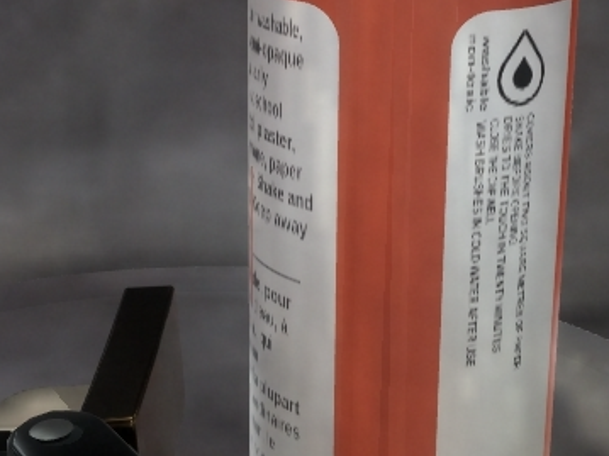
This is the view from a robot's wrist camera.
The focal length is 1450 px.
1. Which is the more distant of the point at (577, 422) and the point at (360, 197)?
the point at (577, 422)
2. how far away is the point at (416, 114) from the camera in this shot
roughly 20.4 cm
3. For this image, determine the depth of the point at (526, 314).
roughly 22.2 cm
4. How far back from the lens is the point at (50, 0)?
roughly 42.4 cm
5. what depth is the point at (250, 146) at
roughly 22.8 cm
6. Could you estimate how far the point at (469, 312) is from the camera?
roughly 21.6 cm
